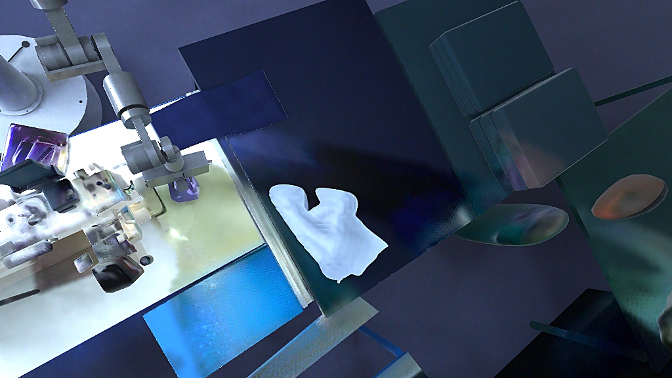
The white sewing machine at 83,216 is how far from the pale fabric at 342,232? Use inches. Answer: 29.8
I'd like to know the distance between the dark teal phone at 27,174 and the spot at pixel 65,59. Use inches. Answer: 11.1
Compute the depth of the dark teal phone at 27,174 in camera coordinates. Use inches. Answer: 28.5
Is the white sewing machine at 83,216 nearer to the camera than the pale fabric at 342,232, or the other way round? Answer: white sewing machine
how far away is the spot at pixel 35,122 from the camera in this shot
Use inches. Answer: 58.1
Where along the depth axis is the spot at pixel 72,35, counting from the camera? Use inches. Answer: 31.4
